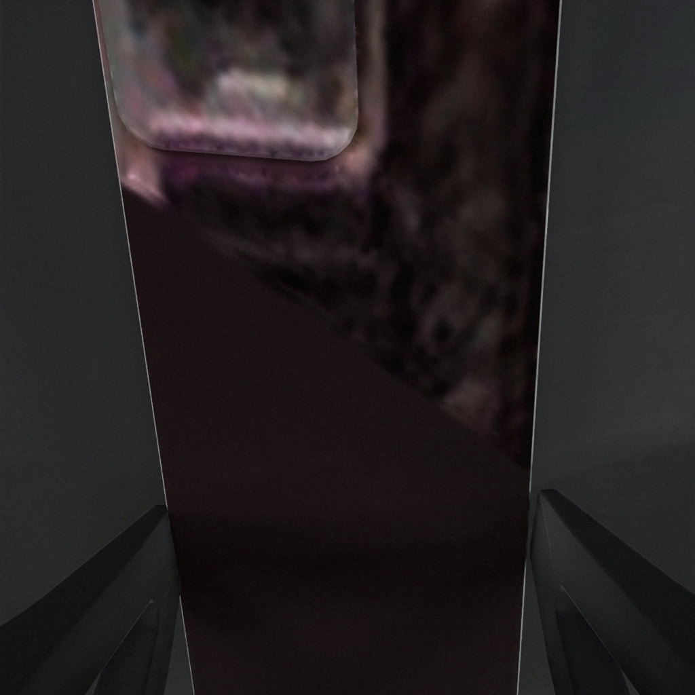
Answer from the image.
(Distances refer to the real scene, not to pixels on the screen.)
[request] how far away is the point at (478, 347) from the point at (386, 639)
Roughly is fine. Write numbers in words.
[reply] Six centimetres.
[request] how far away is the point at (493, 523) from the camera in this shot
Roughly is fine. Write numbers in words.
[reply] Eleven centimetres.
[request] Distance of the point at (386, 639) from the lens? Roughly is fine. Write numbers in words.
[reply] Twelve centimetres.
[request] depth of the point at (478, 347)
Roughly is fine. Write numbers in words.
[reply] Nine centimetres.
[request] What is the direct line distance between the point at (346, 666) and the point at (323, 493)? Roughly is fine. Write numbers in words.
[reply] Four centimetres.
[request] Is the point at (323, 493) set back farther from the camera than the point at (142, 170)? (yes/no)
[reply] Yes.
[request] The point at (142, 170) is how far from the point at (89, 656)? Roughly is fine. Write numbers in words.
[reply] Six centimetres.
